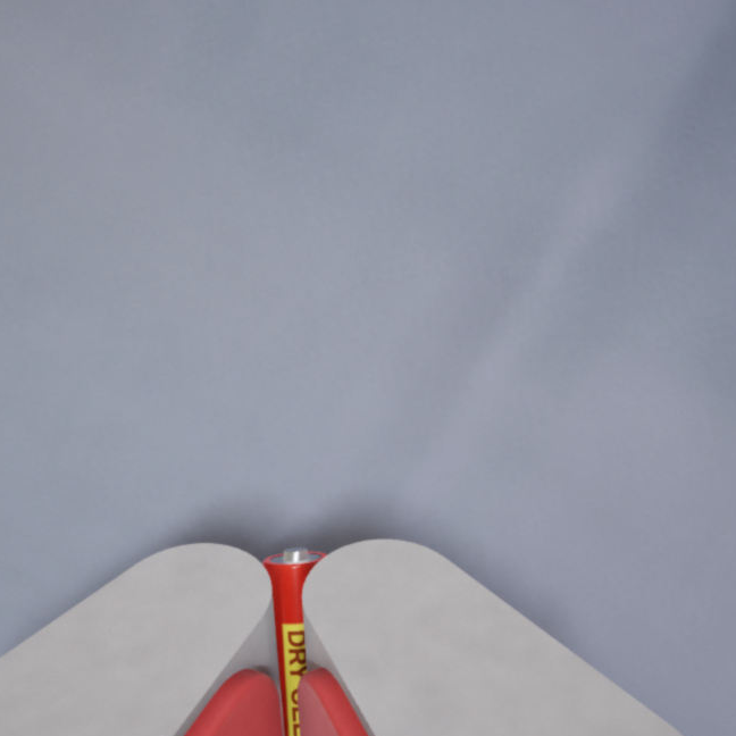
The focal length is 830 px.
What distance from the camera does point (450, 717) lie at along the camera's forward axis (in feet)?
0.27

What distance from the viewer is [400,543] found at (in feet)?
0.35

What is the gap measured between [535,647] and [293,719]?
0.146 feet

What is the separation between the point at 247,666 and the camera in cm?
9.3

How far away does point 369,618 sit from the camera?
0.308 feet

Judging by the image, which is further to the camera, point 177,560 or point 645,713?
point 177,560

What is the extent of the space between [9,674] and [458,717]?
0.153ft

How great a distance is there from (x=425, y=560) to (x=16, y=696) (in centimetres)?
4.7

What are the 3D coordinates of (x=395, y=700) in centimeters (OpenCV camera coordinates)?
(0.3, 3.3, 8.4)

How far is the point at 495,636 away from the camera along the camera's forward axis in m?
0.09

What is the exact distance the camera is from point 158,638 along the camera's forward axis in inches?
3.60

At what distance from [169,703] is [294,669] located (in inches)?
1.45

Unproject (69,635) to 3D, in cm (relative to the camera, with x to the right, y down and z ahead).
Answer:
(-3.3, 3.0, 9.2)

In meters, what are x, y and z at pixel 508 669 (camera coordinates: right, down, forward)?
(0.014, 0.031, 0.087)

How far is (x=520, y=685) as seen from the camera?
85 mm

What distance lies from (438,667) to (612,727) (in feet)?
0.06

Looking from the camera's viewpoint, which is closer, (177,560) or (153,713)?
(153,713)

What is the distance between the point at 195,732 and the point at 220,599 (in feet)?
0.06

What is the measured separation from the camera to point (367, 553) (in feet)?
0.34

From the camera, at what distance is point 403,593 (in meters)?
0.10
